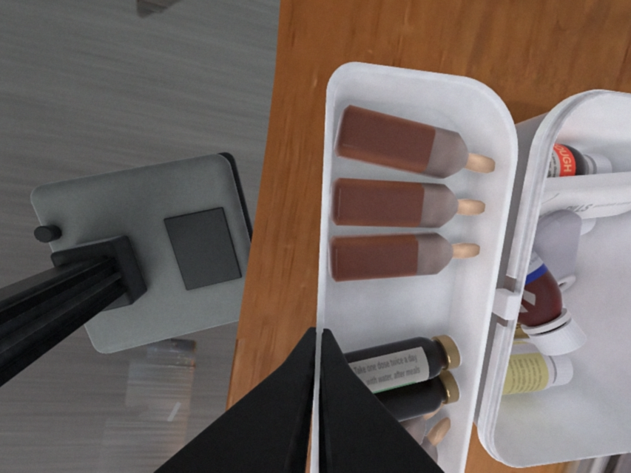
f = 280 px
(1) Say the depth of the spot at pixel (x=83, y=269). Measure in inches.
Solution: 21.7
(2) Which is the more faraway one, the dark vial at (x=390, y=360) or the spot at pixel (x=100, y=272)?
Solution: spot at pixel (x=100, y=272)
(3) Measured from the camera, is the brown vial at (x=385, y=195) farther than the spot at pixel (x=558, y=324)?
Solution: no
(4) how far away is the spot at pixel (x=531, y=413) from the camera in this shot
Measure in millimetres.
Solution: 205
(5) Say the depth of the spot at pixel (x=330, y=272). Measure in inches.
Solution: 4.3
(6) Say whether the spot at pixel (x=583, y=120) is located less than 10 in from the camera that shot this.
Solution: yes
